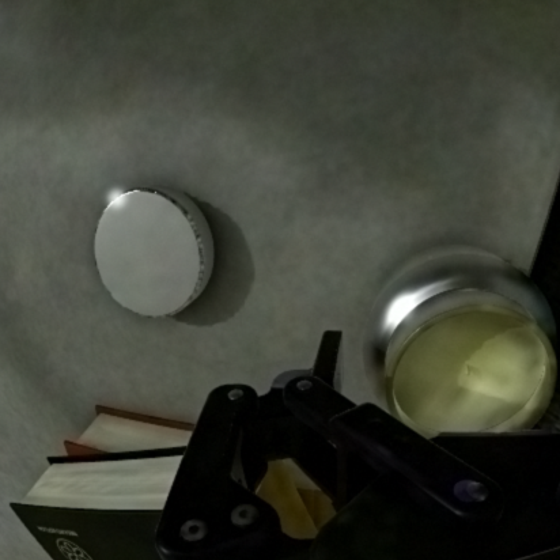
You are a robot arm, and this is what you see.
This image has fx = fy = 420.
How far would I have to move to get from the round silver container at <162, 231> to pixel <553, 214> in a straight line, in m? 0.303 metres.
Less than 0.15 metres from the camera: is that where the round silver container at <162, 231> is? No.
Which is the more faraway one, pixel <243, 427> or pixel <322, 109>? Pixel <322, 109>.
